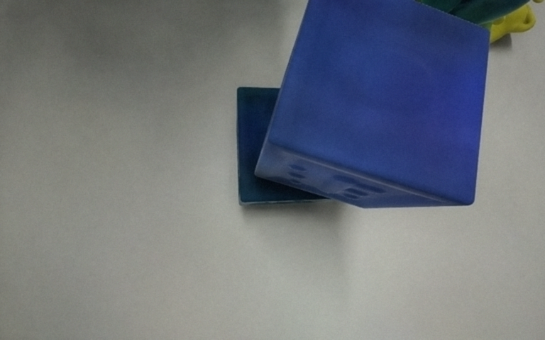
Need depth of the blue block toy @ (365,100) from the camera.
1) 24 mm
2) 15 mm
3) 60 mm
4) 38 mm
3

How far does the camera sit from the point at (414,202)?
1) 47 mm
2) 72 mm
2

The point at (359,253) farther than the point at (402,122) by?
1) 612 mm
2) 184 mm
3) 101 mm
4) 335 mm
3

